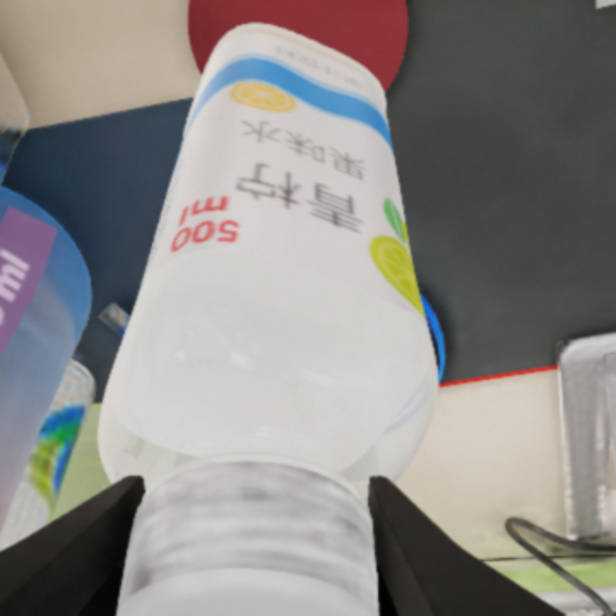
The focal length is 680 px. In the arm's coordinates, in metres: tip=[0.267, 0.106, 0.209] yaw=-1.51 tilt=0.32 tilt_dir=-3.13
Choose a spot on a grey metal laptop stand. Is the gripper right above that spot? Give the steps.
Grey metal laptop stand: pixel (591, 372)
Going straight down, the gripper lands at: (288, 145)
Error right in the image ≈ 0.166 m
Error up in the image ≈ -0.178 m
Image right, in the arm's axes = (cos(yaw), sin(yaw)) = (cos(-1.51), sin(-1.51)) = (0.061, -0.998)
Image up, in the arm's axes = (-sin(yaw), cos(yaw)) = (0.998, 0.061)
Move = error right * image right + error up * image up = 0.166 * (0.061, -0.998) + (-0.178) * (0.998, 0.061) = (-0.168, -0.177) m
New position = tip + move = (0.267, 0.106) + (-0.168, -0.177) = (0.099, -0.071) m
Length of the move = sqrt((-0.168)^2 + (-0.177)^2) = 0.244 m
Lined up (within 0.02 m)? 0.244 >= 0.02, so no
